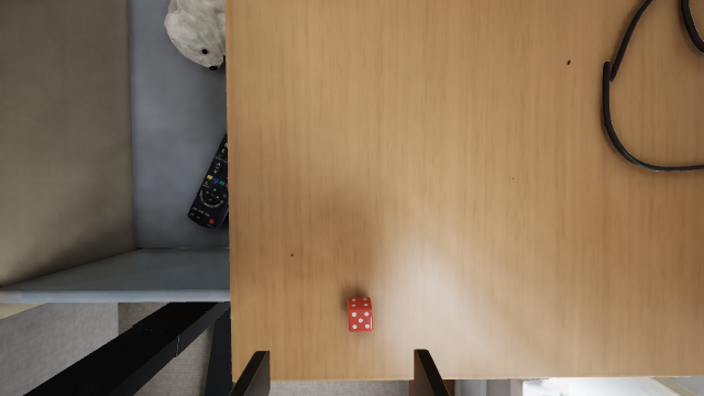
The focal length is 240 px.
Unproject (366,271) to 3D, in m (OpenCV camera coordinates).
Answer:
(0.010, 0.050, 0.162)

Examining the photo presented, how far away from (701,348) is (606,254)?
95mm

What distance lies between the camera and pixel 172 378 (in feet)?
2.956

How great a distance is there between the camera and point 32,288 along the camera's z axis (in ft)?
0.806

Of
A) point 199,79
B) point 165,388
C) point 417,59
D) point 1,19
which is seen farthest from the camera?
point 165,388

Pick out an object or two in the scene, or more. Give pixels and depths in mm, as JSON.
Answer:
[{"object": "small red die", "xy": [364, 322], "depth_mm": 147}, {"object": "black cable", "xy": [605, 102], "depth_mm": 157}]

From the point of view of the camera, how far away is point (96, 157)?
341mm

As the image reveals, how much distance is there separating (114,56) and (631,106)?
0.618 m

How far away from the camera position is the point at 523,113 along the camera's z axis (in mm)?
160

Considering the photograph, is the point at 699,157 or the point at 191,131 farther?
the point at 191,131

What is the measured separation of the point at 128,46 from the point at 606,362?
69.5 centimetres

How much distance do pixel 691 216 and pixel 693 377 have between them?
331 mm

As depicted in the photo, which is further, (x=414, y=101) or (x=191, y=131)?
(x=191, y=131)

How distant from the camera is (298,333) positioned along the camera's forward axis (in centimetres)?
16.3

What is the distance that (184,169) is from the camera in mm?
397

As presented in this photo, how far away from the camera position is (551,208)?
6.37 inches

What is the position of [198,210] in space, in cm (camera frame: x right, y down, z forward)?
(-24.3, 2.0, 37.2)

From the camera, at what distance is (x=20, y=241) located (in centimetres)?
26.3
